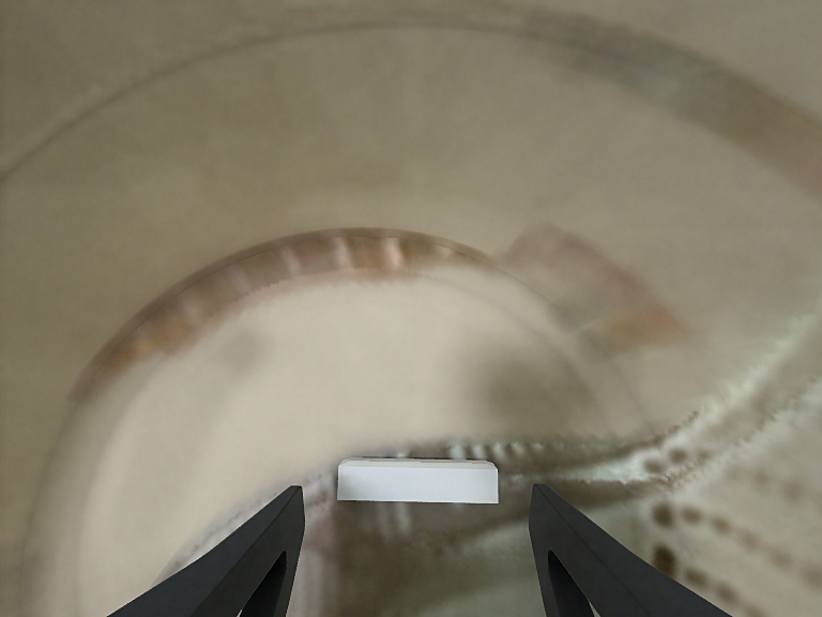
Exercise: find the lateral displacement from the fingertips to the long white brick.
Right: 4 mm
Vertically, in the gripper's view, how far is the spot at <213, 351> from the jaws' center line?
Up: 25 mm
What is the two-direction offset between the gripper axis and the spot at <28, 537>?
Left: 116 mm, down: 21 mm
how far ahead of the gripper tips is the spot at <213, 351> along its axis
About 40 mm
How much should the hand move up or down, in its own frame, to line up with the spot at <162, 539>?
Down: 29 mm
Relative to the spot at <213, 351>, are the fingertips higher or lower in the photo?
Lower
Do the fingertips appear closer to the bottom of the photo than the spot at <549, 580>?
No
